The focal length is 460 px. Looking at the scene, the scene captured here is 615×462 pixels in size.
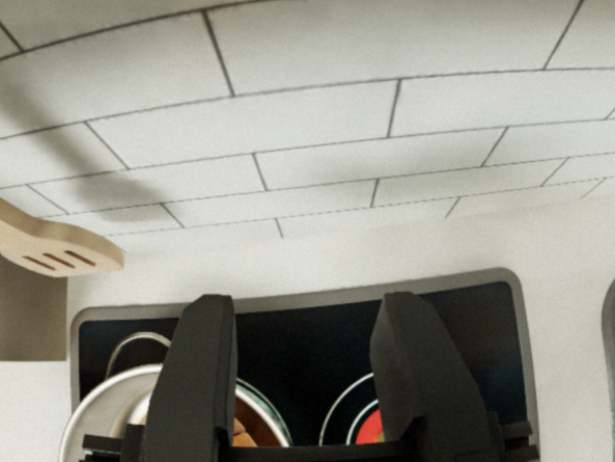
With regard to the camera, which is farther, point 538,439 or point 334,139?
point 538,439

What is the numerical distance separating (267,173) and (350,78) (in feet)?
0.219

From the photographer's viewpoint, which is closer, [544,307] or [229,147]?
[229,147]

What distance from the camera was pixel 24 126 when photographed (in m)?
0.125

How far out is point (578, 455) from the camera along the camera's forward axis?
222 millimetres

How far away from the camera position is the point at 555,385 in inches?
9.27

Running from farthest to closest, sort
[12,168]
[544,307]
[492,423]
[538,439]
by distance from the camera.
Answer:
[544,307], [538,439], [12,168], [492,423]

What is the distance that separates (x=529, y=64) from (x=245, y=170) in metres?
0.112

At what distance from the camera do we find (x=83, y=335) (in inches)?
10.00

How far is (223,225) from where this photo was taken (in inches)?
9.37

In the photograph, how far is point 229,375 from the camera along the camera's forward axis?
91 mm

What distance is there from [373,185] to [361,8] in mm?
113

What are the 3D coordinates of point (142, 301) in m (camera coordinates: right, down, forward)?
(-0.099, 0.044, 0.263)

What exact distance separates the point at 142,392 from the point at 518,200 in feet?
0.802

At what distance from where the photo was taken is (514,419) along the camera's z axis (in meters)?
0.229

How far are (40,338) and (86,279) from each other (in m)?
0.052

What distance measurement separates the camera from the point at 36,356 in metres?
0.222

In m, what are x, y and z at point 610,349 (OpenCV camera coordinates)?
(0.187, 0.076, 0.234)

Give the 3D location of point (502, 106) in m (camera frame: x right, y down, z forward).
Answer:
(0.070, -0.042, 0.147)

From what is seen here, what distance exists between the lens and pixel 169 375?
8.8cm

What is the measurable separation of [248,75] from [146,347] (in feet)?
0.622

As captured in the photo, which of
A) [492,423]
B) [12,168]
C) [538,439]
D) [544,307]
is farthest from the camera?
[544,307]
